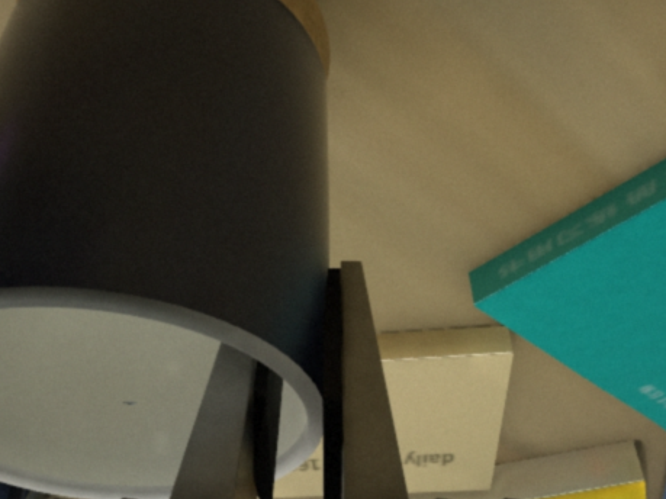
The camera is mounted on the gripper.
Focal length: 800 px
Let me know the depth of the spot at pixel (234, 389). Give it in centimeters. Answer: 12cm or so.
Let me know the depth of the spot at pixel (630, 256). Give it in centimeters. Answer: 30cm or so.
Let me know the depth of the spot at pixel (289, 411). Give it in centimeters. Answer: 16cm or so.
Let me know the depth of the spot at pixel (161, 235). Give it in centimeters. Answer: 12cm or so.
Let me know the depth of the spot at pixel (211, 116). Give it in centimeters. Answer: 14cm or so.
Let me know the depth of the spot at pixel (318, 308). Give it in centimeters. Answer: 14cm or so.
